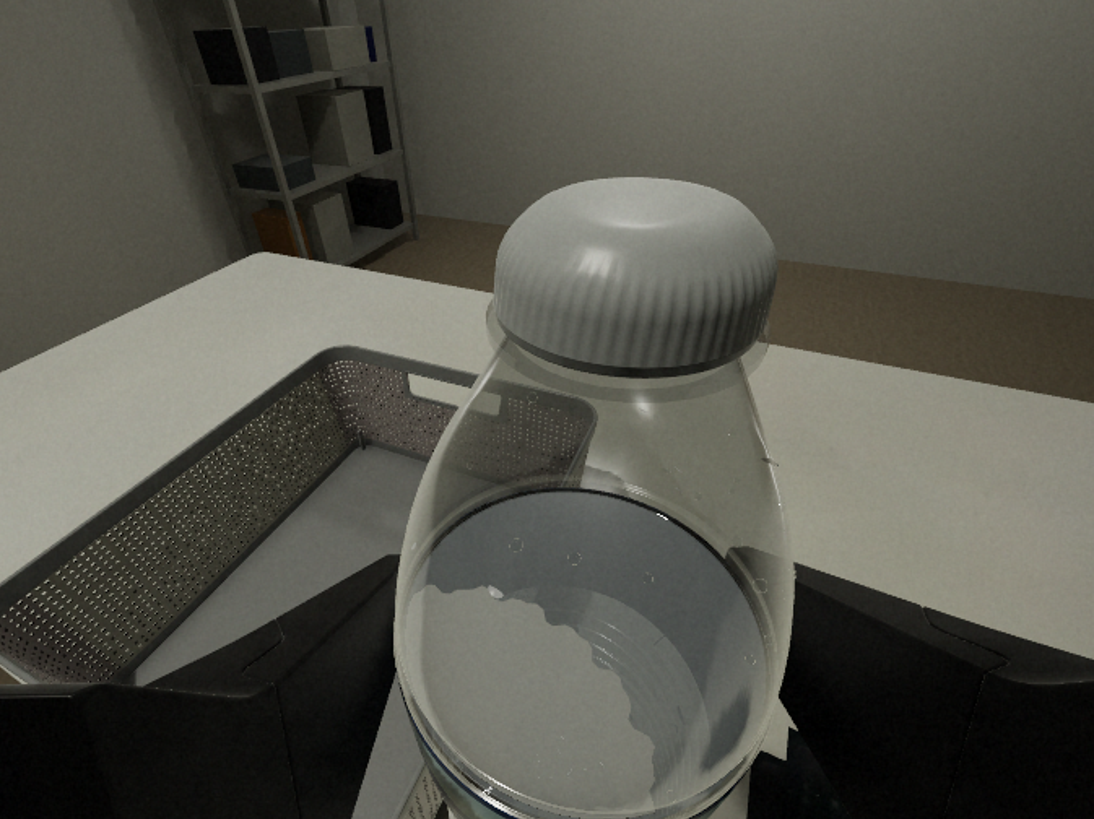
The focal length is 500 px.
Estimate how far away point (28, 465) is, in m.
0.586
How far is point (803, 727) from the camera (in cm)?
8.2
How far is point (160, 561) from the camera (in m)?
0.396
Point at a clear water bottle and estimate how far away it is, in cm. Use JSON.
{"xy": [594, 654], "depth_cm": 5.1}
